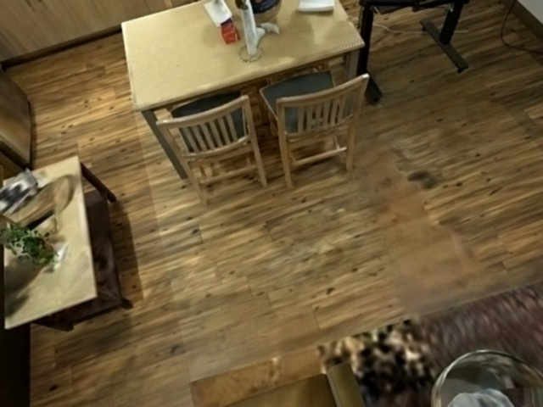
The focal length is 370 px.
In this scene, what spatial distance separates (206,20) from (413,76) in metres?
1.64

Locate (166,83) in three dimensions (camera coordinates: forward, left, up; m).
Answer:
(2.059, 0.577, 0.661)

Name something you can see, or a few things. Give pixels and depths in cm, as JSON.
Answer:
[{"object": "chair", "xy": [310, 103], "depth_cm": 182.9}]

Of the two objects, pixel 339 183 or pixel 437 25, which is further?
pixel 437 25

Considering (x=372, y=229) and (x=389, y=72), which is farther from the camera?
(x=389, y=72)

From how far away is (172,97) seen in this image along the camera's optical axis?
6.600 ft

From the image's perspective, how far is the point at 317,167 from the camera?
2.63 metres

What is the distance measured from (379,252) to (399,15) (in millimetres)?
2184

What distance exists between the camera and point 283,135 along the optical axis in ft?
6.86

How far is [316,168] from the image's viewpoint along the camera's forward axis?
262.9 cm

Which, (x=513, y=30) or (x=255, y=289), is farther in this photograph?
(x=513, y=30)

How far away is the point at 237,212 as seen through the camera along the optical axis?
2536mm

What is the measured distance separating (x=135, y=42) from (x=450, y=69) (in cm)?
231.0

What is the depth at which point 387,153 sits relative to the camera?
2628 mm

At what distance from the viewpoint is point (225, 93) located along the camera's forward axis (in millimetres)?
2424

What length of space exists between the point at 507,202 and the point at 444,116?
753 mm

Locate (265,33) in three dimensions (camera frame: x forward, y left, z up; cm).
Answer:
(216.4, 3.7, 98.4)

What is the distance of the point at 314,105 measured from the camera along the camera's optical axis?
229.5cm
